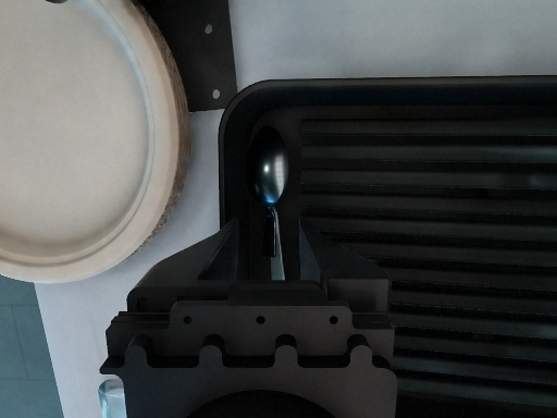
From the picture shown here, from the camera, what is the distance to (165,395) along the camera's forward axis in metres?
0.104

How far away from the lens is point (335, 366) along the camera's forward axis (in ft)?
0.336

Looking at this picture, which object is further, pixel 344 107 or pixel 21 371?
pixel 21 371

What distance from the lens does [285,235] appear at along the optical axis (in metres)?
0.249

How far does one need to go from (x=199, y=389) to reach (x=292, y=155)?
162 mm

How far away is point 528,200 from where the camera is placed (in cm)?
20.7

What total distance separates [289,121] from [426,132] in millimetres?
80

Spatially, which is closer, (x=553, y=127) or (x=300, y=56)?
(x=553, y=127)

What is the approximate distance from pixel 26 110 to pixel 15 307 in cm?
144.1

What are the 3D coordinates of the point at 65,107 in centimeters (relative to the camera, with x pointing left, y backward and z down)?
(14.1, -25.2, -6.7)

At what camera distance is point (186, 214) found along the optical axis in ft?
0.905

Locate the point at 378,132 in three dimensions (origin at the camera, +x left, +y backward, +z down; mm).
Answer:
(-56, -215, -43)

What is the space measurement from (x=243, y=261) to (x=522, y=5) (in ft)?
0.726

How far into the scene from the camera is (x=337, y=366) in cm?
10.2

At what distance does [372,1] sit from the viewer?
0.748ft

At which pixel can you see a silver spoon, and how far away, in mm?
[265, 171], 224 mm

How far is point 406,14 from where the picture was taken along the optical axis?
22.7 centimetres

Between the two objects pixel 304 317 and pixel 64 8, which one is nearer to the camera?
pixel 304 317
